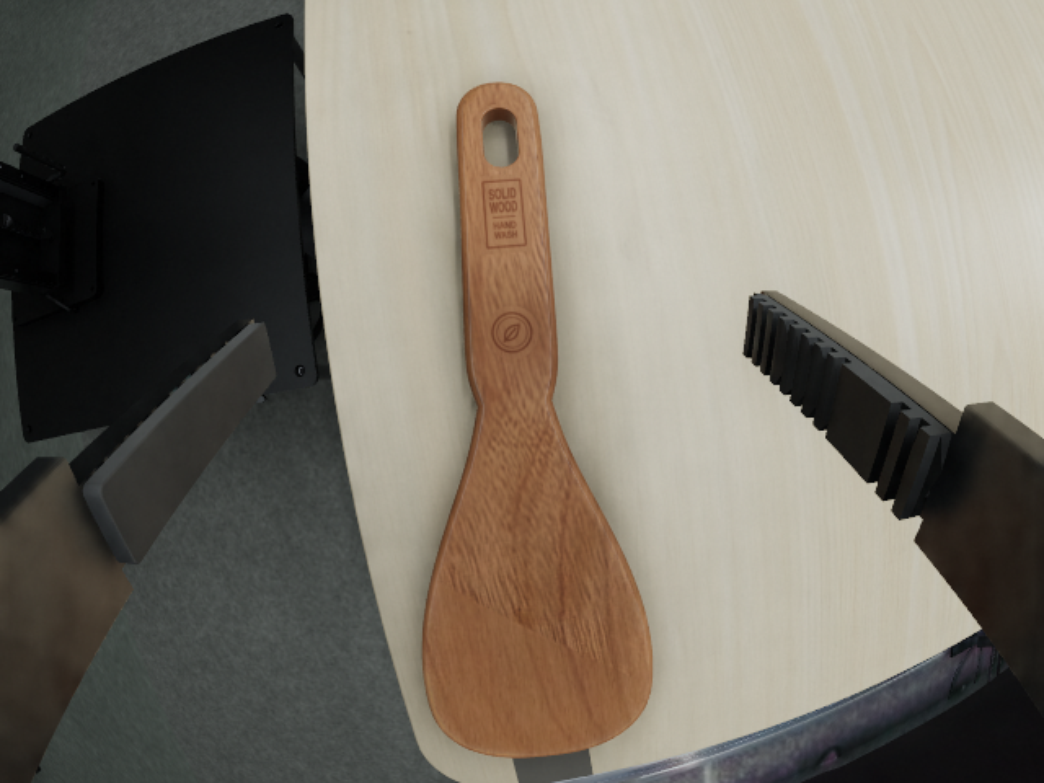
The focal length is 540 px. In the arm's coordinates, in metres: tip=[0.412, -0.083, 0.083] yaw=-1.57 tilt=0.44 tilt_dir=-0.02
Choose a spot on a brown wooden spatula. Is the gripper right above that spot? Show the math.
Brown wooden spatula: at (581, 674)
Going straight down, the gripper lands at: (507, 348)
Offset right in the image ≈ 0.017 m
Offset up in the image ≈ -0.102 m
Image right, in the arm's axes = (cos(yaw), sin(yaw)) = (cos(-1.57), sin(-1.57)) = (0.001, -1.000)
Image up, in the arm's axes = (-sin(yaw), cos(yaw)) = (1.000, 0.001)
Move = offset right · image right + offset up · image up = 0.017 · (0.001, -1.000) + (-0.102) · (1.000, 0.001) = (-0.102, -0.017) m
Goal = tip + move = (0.412, -0.083) + (-0.102, -0.017) = (0.310, -0.100) m
Distance to move = √((-0.102)² + (-0.017)²) = 0.103 m
Lined up (within 0.02 m)? 0.103 ≥ 0.02, so no
